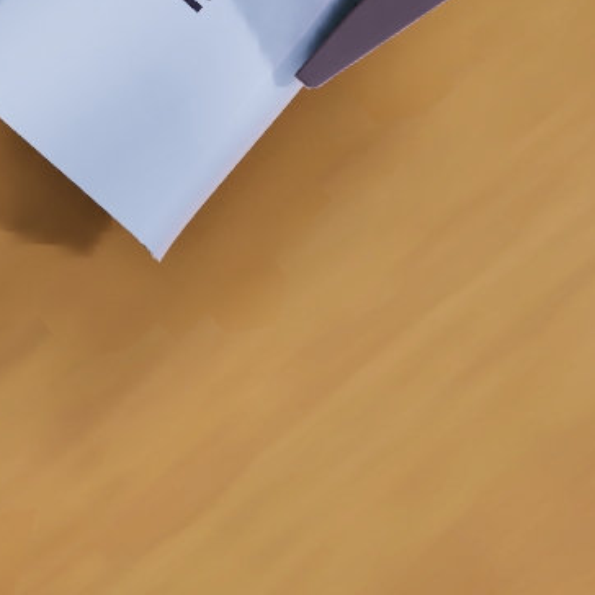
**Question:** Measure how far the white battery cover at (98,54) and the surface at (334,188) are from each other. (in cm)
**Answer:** About 5.2 cm

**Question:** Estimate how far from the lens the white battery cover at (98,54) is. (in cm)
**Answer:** About 19.0 cm

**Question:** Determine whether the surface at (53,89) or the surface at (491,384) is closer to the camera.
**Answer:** The surface at (53,89)

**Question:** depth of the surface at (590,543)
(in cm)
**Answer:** About 23.3 cm

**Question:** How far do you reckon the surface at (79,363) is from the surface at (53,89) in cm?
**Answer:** About 5.1 cm

